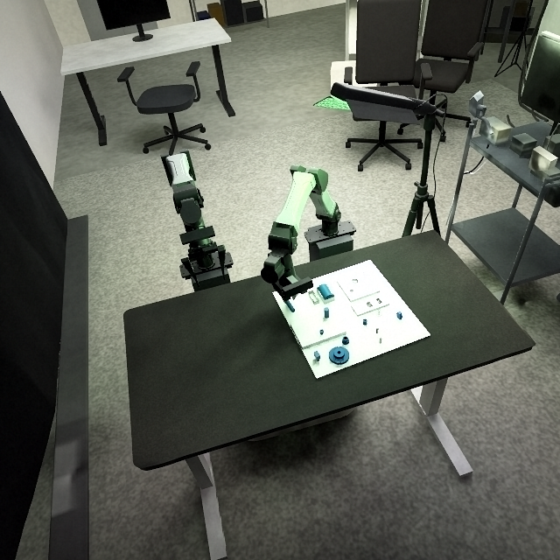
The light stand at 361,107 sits 1.08 metres from the camera.
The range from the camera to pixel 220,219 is 3.37 metres.
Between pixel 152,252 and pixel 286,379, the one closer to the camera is pixel 286,379.
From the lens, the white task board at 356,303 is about 1.50 metres away.
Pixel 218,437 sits 1.23 metres from the camera.
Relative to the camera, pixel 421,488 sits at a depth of 1.89 metres.
